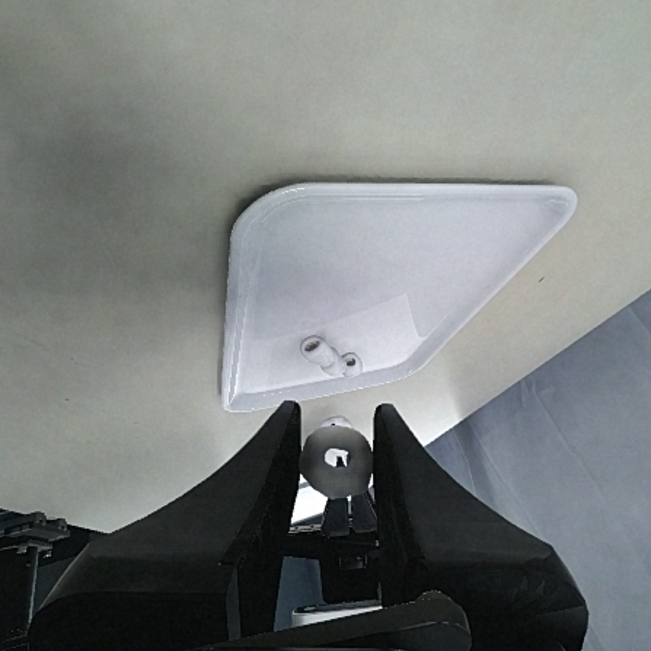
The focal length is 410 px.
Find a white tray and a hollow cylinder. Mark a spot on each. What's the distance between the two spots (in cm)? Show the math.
White tray: pixel (399, 241), depth ≈ 22.0 cm
Hollow cylinder: pixel (360, 474), depth ≈ 10.9 cm
Gap across the image ≈ 8.3 cm
Depth gap = 22.0 - 10.9 = 11.1 cm
Straight-line distance = sqrt(gap across the image^2 + depth gap^2) = sqrt(8.3^2 + 11.1^2) = 13.9 cm
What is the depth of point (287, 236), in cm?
19.1
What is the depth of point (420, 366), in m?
0.401
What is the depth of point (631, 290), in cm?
44.7
